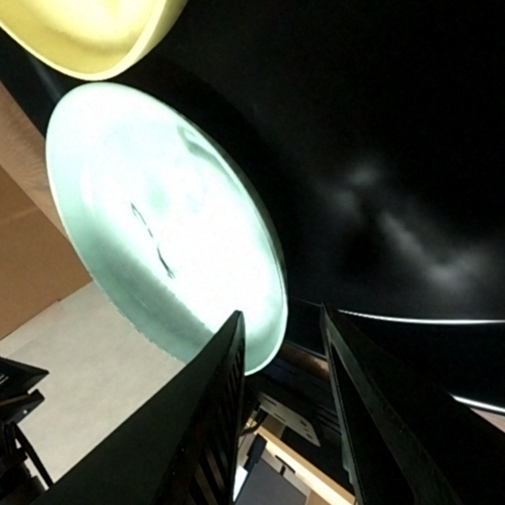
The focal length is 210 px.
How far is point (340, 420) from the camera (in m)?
0.073
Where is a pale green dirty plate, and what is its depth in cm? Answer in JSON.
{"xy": [106, 177], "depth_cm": 14.3}
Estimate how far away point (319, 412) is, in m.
0.197
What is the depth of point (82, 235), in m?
0.169
